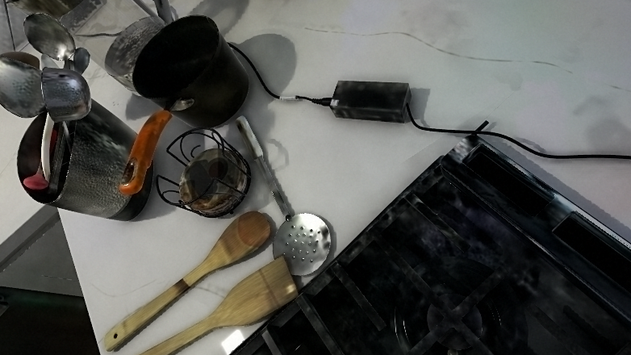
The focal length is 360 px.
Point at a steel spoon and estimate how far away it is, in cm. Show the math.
Pixel: (2, 82)
Edges: (2, 105), (20, 61)
Size in the image = √((20 - 2)² + (105 - 61)²) = 48 px
Real size ≈ 7.5 cm
Depth = focal length · real size / size in the image = 360 · 7.5 / 48 = 56.2 cm
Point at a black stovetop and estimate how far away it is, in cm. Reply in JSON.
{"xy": [449, 315], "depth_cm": 36.9}
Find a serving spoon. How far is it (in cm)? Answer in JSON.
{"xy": [44, 26], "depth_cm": 54.8}
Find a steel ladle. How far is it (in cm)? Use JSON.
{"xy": [69, 89], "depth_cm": 43.1}
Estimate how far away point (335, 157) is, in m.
0.532
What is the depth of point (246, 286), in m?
0.485
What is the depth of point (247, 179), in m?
0.571
